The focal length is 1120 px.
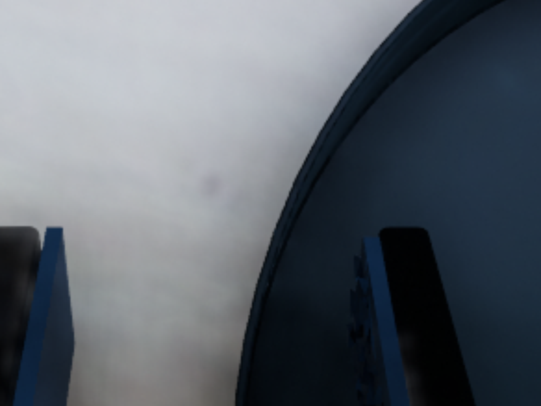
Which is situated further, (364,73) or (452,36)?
(452,36)

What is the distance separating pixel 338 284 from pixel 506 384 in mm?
27

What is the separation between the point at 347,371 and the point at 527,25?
0.191 feet

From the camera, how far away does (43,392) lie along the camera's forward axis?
0.397 ft

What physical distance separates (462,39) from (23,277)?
77mm

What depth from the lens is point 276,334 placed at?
0.160 meters

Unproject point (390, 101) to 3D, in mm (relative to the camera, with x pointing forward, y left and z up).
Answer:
(166, -18, 15)

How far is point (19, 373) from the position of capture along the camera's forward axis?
0.117 m

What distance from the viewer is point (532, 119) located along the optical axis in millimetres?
167

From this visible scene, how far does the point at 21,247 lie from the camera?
0.133 metres

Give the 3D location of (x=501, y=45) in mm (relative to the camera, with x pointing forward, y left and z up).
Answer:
(168, -34, 23)

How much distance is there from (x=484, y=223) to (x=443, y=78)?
0.073 feet

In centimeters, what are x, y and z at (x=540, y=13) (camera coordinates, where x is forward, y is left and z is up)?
(16.9, -4.0, 2.8)

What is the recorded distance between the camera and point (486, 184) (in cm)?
16.5

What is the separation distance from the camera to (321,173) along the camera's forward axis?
0.164 meters

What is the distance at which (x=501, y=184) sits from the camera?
165mm

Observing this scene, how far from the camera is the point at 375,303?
129mm

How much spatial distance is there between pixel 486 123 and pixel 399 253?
0.040m
